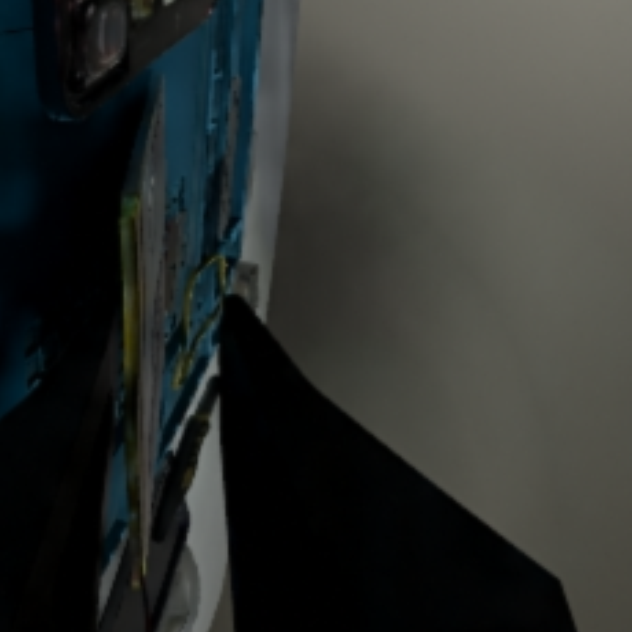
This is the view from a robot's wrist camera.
Operator: What is the distance between the flat battery near (133, 204) and point (188, 435), measured point to point? (Unit: centimetres)
Robot: 18.7 centimetres.
Operator: Answer this for the image: the flat battery near (133, 204) closer to the camera than point (188, 435)? Yes or no?
Robot: Yes.
Operator: Point (410, 375) is how far from the camera? (Unit: centimetres)
Robot: 71.9 centimetres.
Operator: How far away does point (484, 553) sit from the point where this was shot? (Unit: centimetres)
Robot: 5.3 centimetres.
